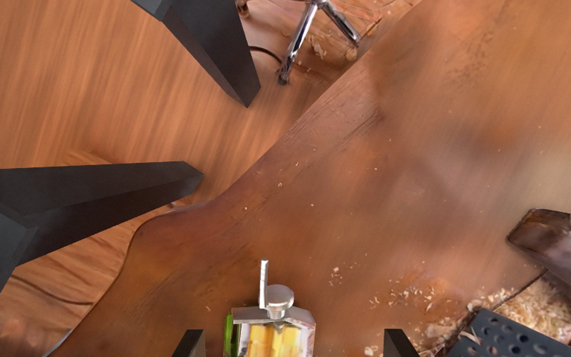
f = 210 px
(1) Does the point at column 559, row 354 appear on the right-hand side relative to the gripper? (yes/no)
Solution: Yes
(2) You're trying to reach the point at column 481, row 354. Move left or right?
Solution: Right
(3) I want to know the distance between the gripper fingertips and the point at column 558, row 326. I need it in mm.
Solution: Approx. 403 mm
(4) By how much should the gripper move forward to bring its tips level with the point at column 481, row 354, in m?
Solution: Approx. 0.108 m
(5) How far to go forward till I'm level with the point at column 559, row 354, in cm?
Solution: Approx. 6.8 cm
